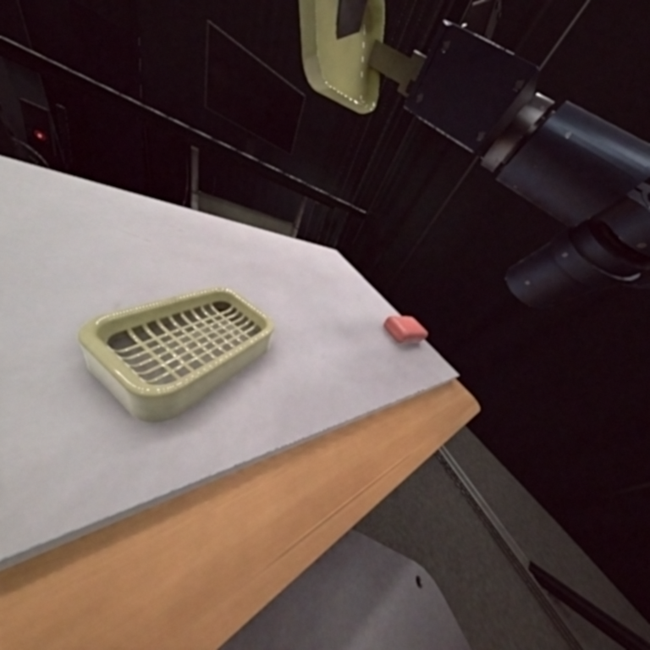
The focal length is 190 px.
Prompt: Which one is farther, camera-wise: the light green soap dish @ 145,402 or the spot at 454,134? Tell me briefly.
Response: I think the spot at 454,134.

Prompt: How distant is the light green soap dish @ 145,402 from the pink soap bar @ 413,333? Tell me briefly.
Response: Around 350 millimetres.

Prompt: What's the as-the-crow-flies distance from the spot at 475,163 to the spot at 454,134? Tell me briefly.
Response: About 1431 millimetres.

Prompt: Work out how far the pink soap bar @ 413,333 is from the camera's viewpoint. Tell me briefly.
Response: Approximately 340 millimetres.

Prompt: Tell me how far into the scene the spot at 195,578 sits, measured from the camera. Tell me briefly.
Response: I'd estimate 104 millimetres.

Prompt: Now determine: the spot at 615,537 or the spot at 87,628, which is farther from the camera? Tell me briefly.
Response: The spot at 615,537, by depth.

